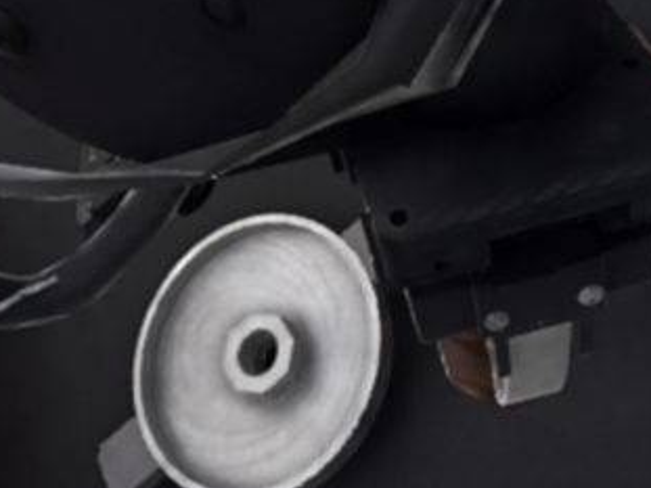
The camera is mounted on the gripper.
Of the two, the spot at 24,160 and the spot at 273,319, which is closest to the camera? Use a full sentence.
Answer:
Comparing the spot at 24,160 with the spot at 273,319, the nearer to the camera is the spot at 273,319.
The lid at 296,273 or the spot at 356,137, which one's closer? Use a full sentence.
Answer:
Between the spot at 356,137 and the lid at 296,273, the lens is nearest to the spot at 356,137.
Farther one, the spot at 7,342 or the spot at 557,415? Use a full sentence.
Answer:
Looking at the spot at 7,342 and the spot at 557,415, the one further back is the spot at 7,342.
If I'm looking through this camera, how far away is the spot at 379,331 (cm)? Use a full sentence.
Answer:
The spot at 379,331 has a depth from the camera of 32.1 centimetres.
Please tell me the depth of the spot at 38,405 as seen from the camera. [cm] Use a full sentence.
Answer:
The range from the camera to the spot at 38,405 is 42.7 centimetres.
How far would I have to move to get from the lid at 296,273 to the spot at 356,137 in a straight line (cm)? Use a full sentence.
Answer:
The vector from the lid at 296,273 to the spot at 356,137 has a length of 20.1 centimetres.
